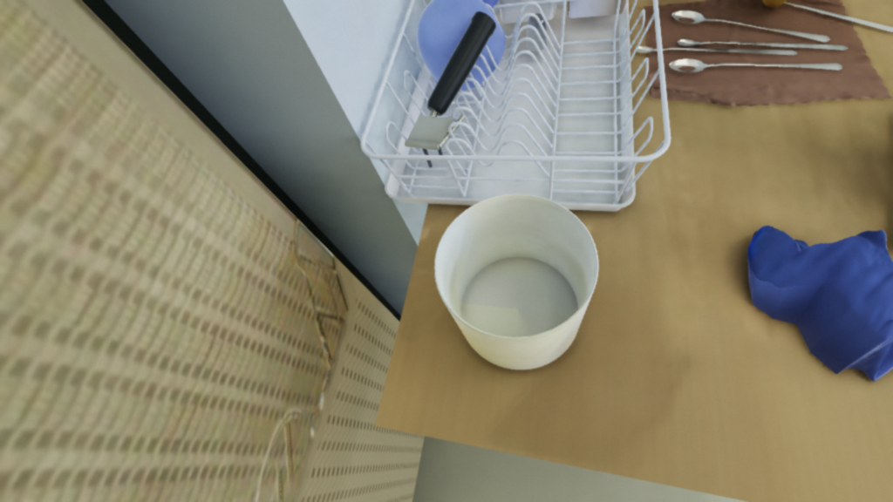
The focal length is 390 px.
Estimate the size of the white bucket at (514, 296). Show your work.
Real span: about 15.5 cm
Edge pixels: (480, 355), (544, 197)
Span in the image = sqrt((544 - 480)^2 + (355 - 197)^2) = 170 px
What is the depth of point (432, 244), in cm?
48.1
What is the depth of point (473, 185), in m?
0.51
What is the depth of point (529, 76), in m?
0.58
